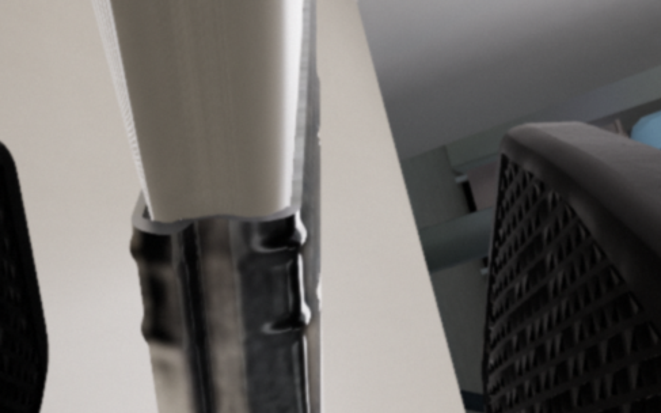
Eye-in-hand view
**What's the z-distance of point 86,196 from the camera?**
Approx. 0.356 m

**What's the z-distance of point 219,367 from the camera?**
Approx. 0.063 m

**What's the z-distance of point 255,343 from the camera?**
Approx. 0.062 m

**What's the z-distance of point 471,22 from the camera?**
Approx. 0.944 m

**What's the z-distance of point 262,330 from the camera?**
Approx. 0.062 m

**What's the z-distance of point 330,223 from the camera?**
Approx. 0.590 m

